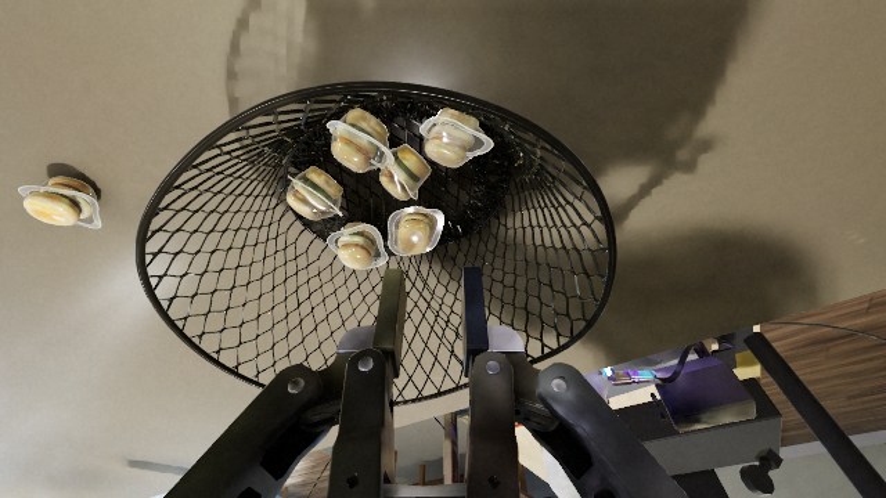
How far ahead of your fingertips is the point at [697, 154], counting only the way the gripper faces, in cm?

10.7 centimetres

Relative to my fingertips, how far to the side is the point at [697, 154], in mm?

167 millimetres to the right

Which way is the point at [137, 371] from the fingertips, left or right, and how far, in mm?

343 millimetres to the left

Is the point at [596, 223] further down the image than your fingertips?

no

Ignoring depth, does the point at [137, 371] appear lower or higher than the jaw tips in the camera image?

lower

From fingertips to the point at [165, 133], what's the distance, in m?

0.196 metres

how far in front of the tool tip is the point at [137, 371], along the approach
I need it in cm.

9.7 centimetres

